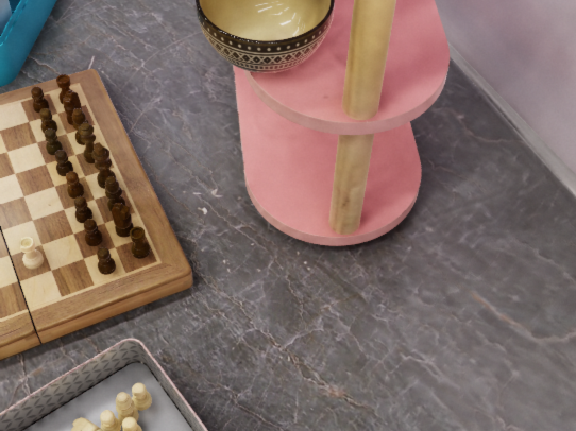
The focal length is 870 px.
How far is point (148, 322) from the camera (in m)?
0.798
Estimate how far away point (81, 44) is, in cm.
101.0
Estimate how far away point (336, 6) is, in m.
0.784
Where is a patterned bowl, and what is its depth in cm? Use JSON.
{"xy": [232, 10], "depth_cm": 74.5}
